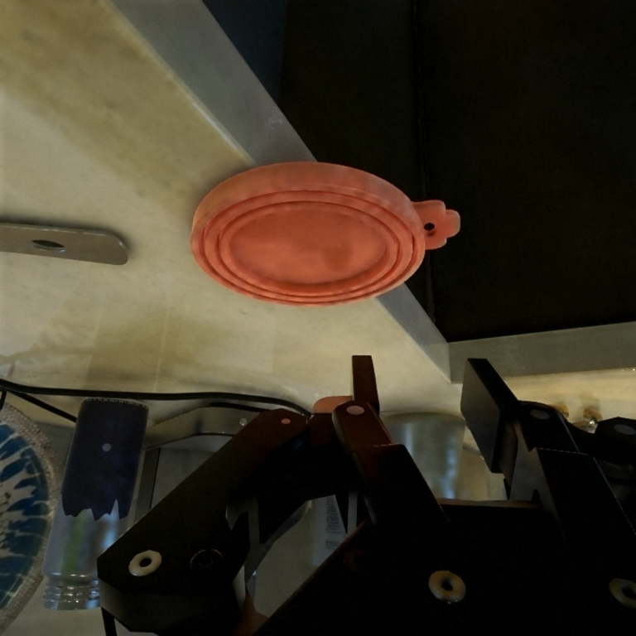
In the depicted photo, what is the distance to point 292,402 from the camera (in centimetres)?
48.4

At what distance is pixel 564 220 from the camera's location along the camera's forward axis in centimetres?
42.6

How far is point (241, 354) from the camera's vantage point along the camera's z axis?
1.124 feet

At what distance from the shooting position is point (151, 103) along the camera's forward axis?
13.0 cm

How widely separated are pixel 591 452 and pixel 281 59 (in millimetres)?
217

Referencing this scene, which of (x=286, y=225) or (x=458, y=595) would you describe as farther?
(x=286, y=225)

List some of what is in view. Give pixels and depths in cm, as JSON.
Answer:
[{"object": "round lid", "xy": [252, 216], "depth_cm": 16.2}]

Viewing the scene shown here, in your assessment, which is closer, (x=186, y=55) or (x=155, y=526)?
(x=155, y=526)

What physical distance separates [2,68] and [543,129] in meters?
0.485

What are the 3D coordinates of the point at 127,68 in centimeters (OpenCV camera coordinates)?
(-5.0, -6.5, 11.9)

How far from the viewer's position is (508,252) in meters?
0.439

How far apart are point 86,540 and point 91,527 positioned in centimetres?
1.2

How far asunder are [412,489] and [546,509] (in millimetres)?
26

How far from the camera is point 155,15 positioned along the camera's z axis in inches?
4.70

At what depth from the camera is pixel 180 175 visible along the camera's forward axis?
158 millimetres

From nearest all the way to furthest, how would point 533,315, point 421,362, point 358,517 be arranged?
point 358,517
point 421,362
point 533,315

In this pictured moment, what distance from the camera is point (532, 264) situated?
0.424 metres

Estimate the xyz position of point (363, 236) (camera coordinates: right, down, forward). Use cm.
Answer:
(1.8, -3.2, 18.3)
